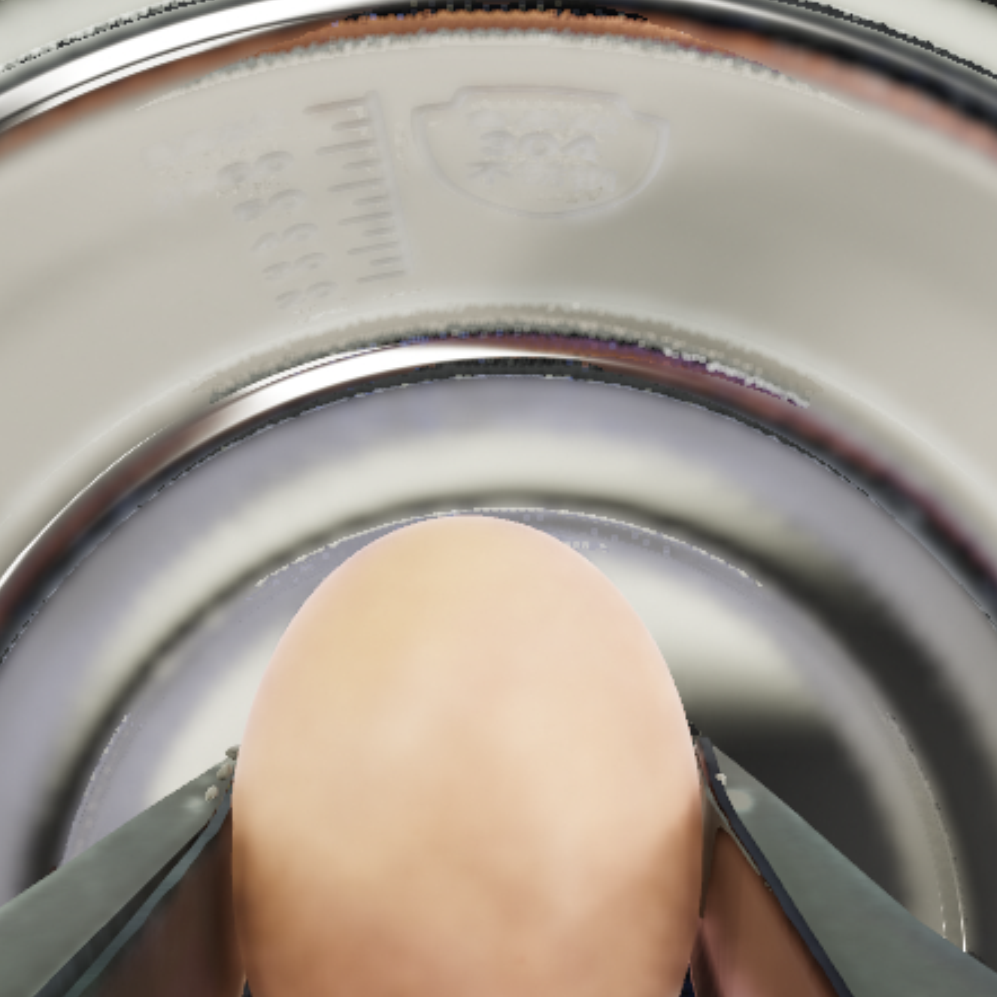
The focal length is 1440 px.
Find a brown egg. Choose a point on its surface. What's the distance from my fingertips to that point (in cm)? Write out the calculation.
Where the fingertips would meet: at (470, 797), depth ≈ 14.0 cm
Brown egg: at (447, 707), depth ≈ 11.2 cm
Forward = object depth - fingertip depth = 11.2 - 14.0 = -2.8 cm
Right of the fingertips ≈ 0.0 cm
Down from the fingertips ≈ -0.9 cm
Straight-line distance = √(forward² + right² + down²) = √((-2.8)² + 0.0² + (-0.9)²) = 2.9 cm
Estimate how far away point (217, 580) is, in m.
0.219
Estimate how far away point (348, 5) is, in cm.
14.6
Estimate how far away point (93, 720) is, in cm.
21.7
